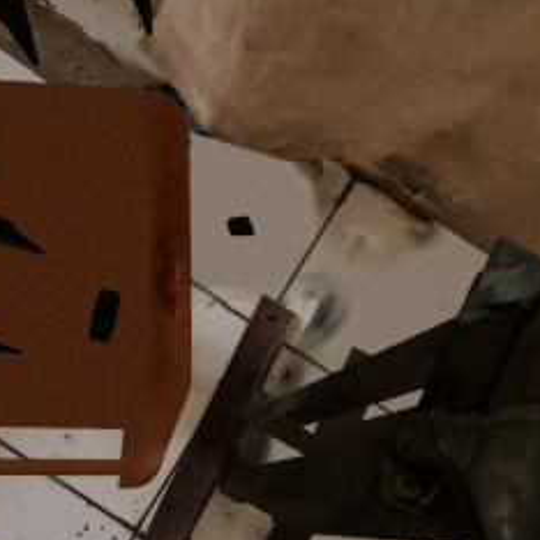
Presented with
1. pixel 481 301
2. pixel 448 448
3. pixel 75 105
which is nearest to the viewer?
pixel 448 448

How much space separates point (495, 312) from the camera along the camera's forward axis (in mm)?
551

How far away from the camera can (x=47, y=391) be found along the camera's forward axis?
68.6 cm

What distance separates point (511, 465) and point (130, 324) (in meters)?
0.352

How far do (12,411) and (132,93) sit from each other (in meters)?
0.286

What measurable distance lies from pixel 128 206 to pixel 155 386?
0.149m

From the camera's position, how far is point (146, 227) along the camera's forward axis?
739 millimetres

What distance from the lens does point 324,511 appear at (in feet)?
3.221

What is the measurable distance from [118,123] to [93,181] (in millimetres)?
56

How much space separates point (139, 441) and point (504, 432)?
1.332ft

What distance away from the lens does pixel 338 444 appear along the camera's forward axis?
1.072 meters

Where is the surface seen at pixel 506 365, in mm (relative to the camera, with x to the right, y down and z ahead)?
(128, 52, 518)

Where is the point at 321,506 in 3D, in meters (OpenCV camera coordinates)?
(0.055, 0.256, 0.998)

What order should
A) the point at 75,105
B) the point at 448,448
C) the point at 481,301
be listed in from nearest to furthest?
the point at 448,448, the point at 481,301, the point at 75,105

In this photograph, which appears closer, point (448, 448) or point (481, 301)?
point (448, 448)

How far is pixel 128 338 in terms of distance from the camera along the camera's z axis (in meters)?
0.712

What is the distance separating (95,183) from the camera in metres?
0.738

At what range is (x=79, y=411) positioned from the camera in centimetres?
69.4

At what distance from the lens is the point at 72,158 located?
0.738m

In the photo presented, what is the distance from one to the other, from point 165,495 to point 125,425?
0.451 meters

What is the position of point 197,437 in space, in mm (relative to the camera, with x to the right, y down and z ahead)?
(-94, 216, 1171)
